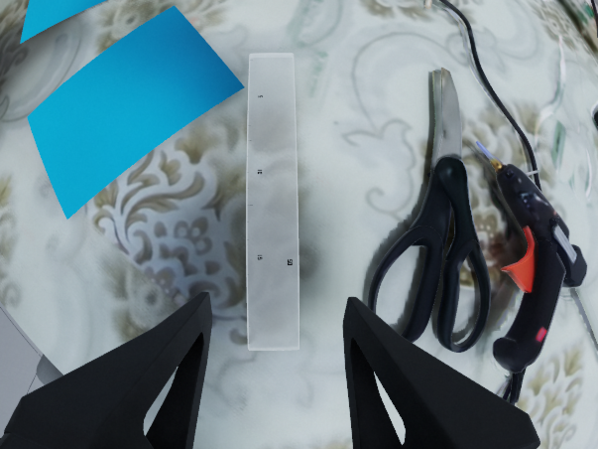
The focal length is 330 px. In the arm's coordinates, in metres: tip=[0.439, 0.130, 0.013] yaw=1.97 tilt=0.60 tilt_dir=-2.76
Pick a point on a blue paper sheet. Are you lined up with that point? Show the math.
Blue paper sheet: at (111, 103)
Going straight down, the gripper lands at: (276, 291)
Gap right in the picture: about -0.121 m
Gap up in the picture: about 0.120 m
Picture right, in the arm's axes = (cos(yaw), sin(yaw)) = (cos(1.97), sin(1.97)) = (-0.389, 0.921)
Picture up, in the arm's axes = (-sin(yaw), cos(yaw)) = (-0.921, -0.389)
Move = gap right * picture right + gap up * picture up = -0.121 * (-0.389, 0.921) + 0.120 * (-0.921, -0.389) = (-0.063, -0.158) m
Target = tip + move = (0.439, 0.130) + (-0.063, -0.158) = (0.376, -0.028) m
Length of the move = sqrt((-0.063)^2 + (-0.158)^2) = 0.170 m
Lined up (within 0.02 m)? 0.170 >= 0.02, so no
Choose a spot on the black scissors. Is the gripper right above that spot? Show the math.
Black scissors: at (453, 177)
Going straight down, the gripper lands at: (276, 291)
Gap right in the picture: about 0.107 m
Gap up in the picture: about 0.071 m
Picture right, in the arm's axes = (cos(yaw), sin(yaw)) = (cos(1.97), sin(1.97)) = (-0.389, 0.921)
Picture up, in the arm's axes = (-sin(yaw), cos(yaw)) = (-0.921, -0.389)
Move = gap right * picture right + gap up * picture up = 0.107 * (-0.389, 0.921) + 0.071 * (-0.921, -0.389) = (-0.107, 0.071) m
Target = tip + move = (0.439, 0.130) + (-0.107, 0.071) = (0.332, 0.201) m
Length of the move = sqrt((-0.107)^2 + 0.071^2) = 0.128 m
Lined up (within 0.02 m)? 0.128 >= 0.02, so no
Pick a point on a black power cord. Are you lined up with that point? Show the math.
Black power cord: at (473, 46)
Going straight down, the gripper lands at: (276, 291)
Gap right in the picture: about 0.150 m
Gap up in the picture: about 0.188 m
Picture right, in the arm's axes = (cos(yaw), sin(yaw)) = (cos(1.97), sin(1.97)) = (-0.389, 0.921)
Picture up, in the arm's axes = (-sin(yaw), cos(yaw)) = (-0.921, -0.389)
Move = gap right * picture right + gap up * picture up = 0.150 * (-0.389, 0.921) + 0.188 * (-0.921, -0.389) = (-0.231, 0.065) m
Target = tip + move = (0.439, 0.130) + (-0.231, 0.065) = (0.208, 0.195) m
Length of the move = sqrt((-0.231)^2 + 0.065^2) = 0.240 m
Lined up (within 0.02 m)? 0.240 >= 0.02, so no
